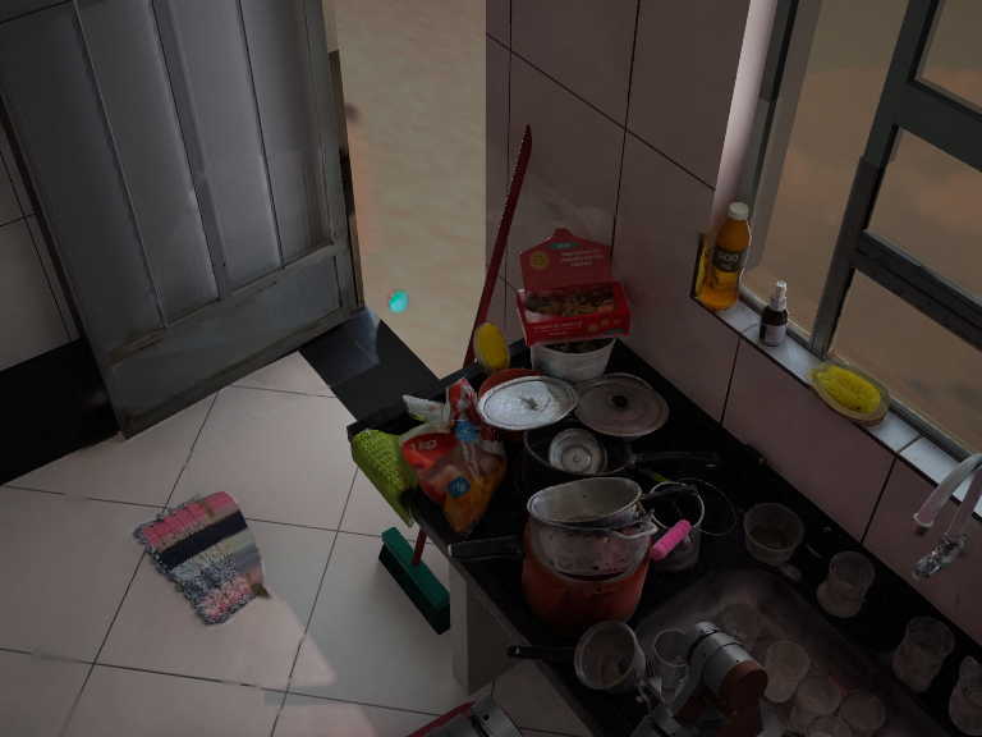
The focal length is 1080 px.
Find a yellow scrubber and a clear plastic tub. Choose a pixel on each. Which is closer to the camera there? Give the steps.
Yellow scrubber: at (848, 385), depth ≈ 174.2 cm
Clear plastic tub: at (766, 534), depth ≈ 195.5 cm
Comparison: 174.2 < 195.5
Closer: yellow scrubber
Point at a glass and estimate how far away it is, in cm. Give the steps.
Location: (785, 665)
Edge pixels: (786, 641), (786, 700)
Size in the image = 700 - 641 = 59 px
True size ≈ 10.4 cm
Depth = focal length * true size / size in the image = 1080 * 10.4 / 59 = 190.4 cm
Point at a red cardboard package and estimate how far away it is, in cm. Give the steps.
Location: (586, 303)
Edge pixels: (564, 227), (577, 341)
Size in the image = sqrt((577 - 564)^2 + (341 - 227)^2) = 115 px
True size ≈ 22.8 cm
Depth = focal length * true size / size in the image = 1080 * 22.8 / 115 = 214.1 cm
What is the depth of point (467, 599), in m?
2.366
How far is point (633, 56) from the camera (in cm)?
180.8
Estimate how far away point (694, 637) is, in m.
1.403
